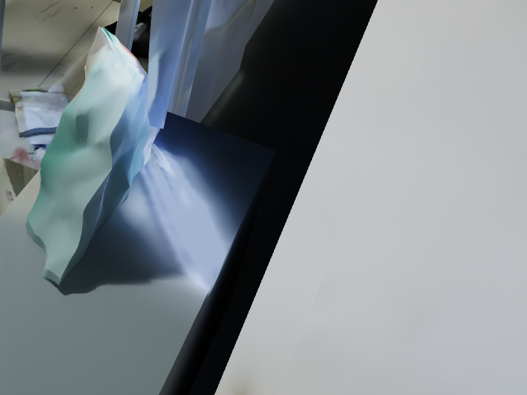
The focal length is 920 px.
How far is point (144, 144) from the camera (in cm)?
173.0
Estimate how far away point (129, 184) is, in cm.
171.6
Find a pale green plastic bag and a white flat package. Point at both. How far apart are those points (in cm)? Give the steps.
Pale green plastic bag: pixel (108, 131), depth ≈ 151.3 cm
White flat package: pixel (29, 116), depth ≈ 256.5 cm
Offset across the image ≈ 34.3 cm
Depth offset = 256.5 − 151.3 = 105.2 cm
Total distance = √(offset across the image² + depth offset²) = √(34.3² + 105.2²) = 110.7 cm
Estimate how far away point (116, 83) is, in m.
1.534
